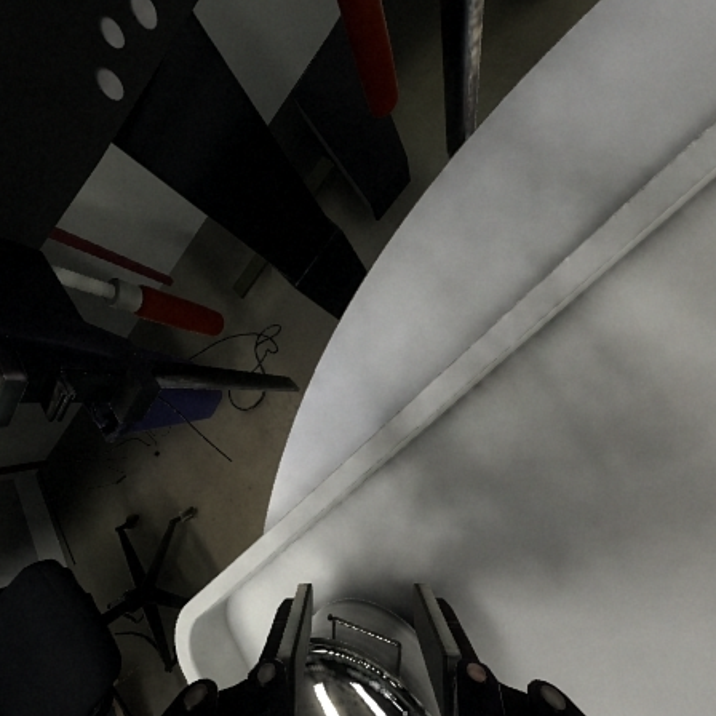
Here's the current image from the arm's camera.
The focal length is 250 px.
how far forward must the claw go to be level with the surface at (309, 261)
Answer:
12.5 cm
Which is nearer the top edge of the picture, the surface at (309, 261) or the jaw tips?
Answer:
the surface at (309, 261)
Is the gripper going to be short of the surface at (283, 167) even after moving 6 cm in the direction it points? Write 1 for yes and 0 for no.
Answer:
0
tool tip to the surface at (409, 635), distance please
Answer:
3.3 cm
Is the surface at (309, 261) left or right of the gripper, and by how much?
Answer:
4.8 cm to the left
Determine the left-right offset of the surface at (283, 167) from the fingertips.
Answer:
5.4 cm to the left
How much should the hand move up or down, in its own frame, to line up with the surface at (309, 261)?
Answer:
24.7 cm up
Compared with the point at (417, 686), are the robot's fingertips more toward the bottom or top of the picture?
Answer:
top
